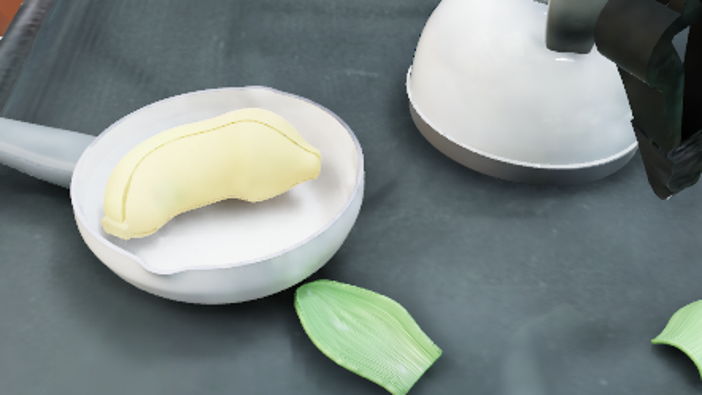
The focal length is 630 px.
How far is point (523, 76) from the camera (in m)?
0.270
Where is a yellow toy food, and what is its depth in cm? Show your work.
Position in the image: (186, 181)
Opposite edges: (103, 199), (303, 138)
Apparent size = √((303 − 103)² + (199 − 138)²) = 209 px
Real size ≈ 8.3 cm
Distance from the camera = focal length × real size / apparent size = 630 × 8.3 / 209 = 25.0 cm
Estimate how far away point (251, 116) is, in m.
0.256
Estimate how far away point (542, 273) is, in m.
0.264
